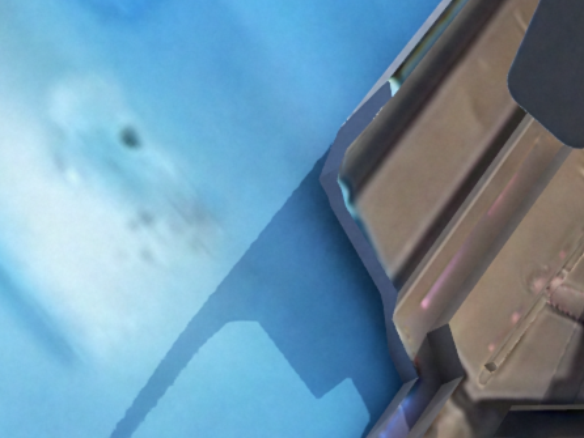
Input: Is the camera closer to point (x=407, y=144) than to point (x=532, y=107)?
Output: No
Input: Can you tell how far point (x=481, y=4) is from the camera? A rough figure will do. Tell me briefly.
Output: Maybe 12 in.
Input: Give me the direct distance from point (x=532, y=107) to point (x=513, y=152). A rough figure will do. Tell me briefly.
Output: Somewhere around 3 in.
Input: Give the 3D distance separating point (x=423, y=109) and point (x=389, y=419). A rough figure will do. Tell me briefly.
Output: About 2 in, straight-line.
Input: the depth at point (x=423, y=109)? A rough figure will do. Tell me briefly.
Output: Point (x=423, y=109) sits about 12 in away.
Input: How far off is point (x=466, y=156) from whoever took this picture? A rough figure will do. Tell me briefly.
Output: About 12 in from the camera.
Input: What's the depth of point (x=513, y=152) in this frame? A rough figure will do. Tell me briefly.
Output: The depth is 12 in.
